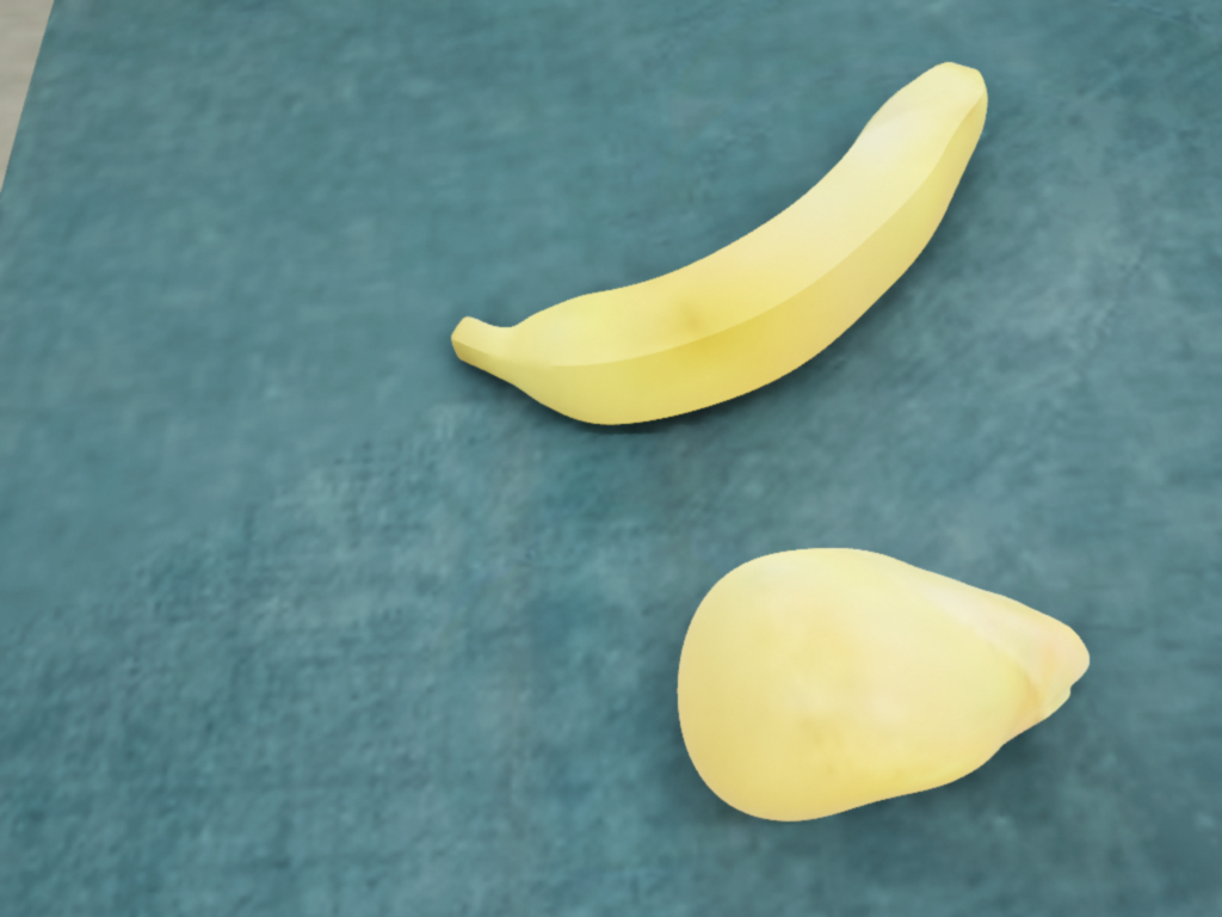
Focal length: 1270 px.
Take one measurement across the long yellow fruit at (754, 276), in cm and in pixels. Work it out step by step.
Physical size ≈ 14.1 cm
Endpoints: (531, 396), (967, 163)
Size in the image = √((967 - 531)² + (396 - 163)²) = 494 px
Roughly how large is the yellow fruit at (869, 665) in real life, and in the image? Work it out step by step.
Physical size ≈ 8.1 cm
Endpoints: (679, 716), (1052, 618)
Size in the image = √((1052 - 679)² + (716 - 618)²) = 386 px
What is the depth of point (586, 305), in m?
0.325
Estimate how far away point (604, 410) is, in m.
0.329
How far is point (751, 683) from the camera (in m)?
0.239
